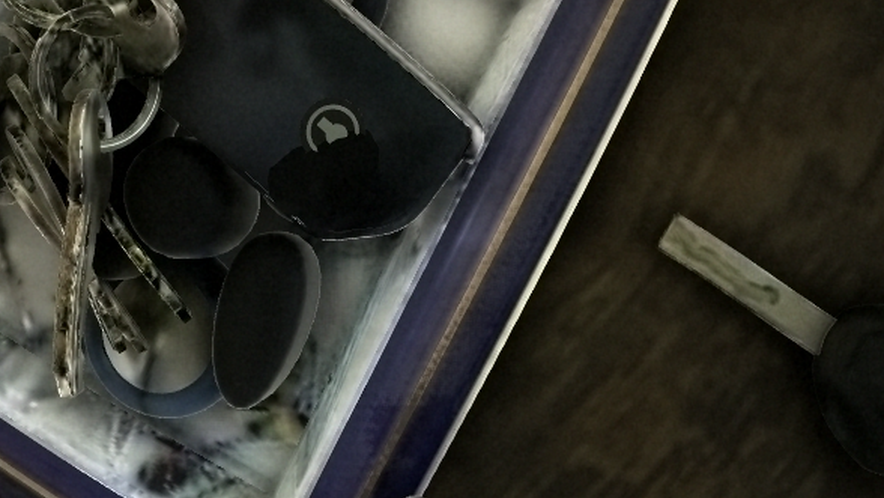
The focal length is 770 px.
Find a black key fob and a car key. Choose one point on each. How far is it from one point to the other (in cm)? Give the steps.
Black key fob: pixel (172, 172), depth ≈ 12.5 cm
Car key: pixel (298, 77), depth ≈ 11.8 cm
Gap in the image plane ≈ 2.6 cm
Depth gap = 12.5 - 11.8 = 0.7 cm
Straight-line distance = √(gap in the image plane² + depth gap²) = √(2.6² + 0.7²) = 2.7 cm
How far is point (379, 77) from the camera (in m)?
0.119
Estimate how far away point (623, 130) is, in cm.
14.5
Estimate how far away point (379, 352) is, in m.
0.134
